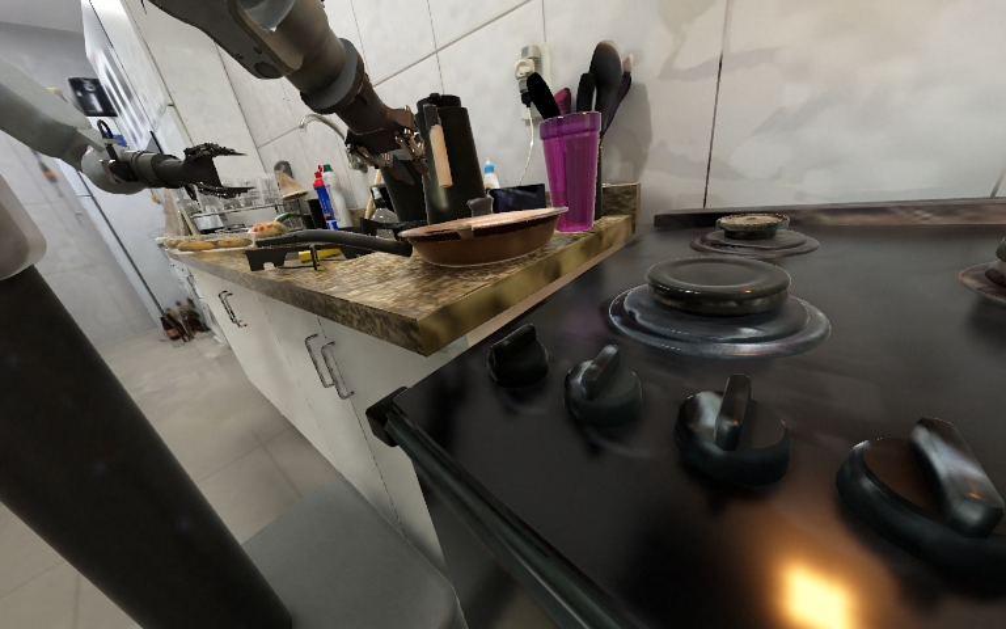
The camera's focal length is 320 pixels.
To grasp the stove knob at (595,380), the gripper must open about 45 mm.
The distance of the black burner cap at (693,279) from the purple cup at (571,155) is about 350 mm.
